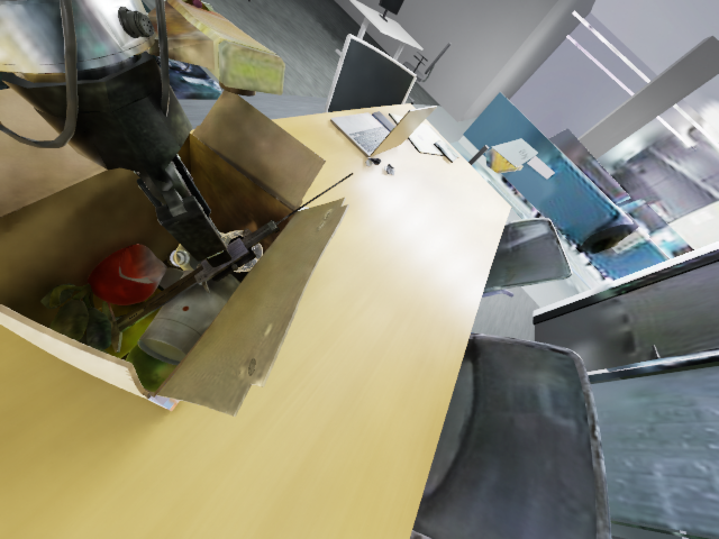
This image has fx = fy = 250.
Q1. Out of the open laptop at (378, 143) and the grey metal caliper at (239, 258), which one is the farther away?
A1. the open laptop

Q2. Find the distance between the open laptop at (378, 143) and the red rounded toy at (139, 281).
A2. I'd say 99.9 cm.

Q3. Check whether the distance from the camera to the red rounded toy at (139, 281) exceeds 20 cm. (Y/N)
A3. Y

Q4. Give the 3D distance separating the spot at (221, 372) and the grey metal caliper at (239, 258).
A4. The distance is about 17.0 cm.

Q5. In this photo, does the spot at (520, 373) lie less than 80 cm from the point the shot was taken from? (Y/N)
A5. Y

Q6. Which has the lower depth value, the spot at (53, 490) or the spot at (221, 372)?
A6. That's the spot at (221, 372).

